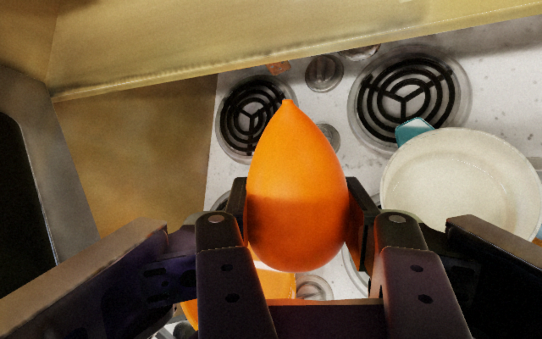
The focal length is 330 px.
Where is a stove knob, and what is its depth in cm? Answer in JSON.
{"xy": [322, 76], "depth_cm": 42.6}
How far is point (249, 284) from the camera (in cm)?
6.1
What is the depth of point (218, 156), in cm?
50.5
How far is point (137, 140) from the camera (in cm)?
39.6
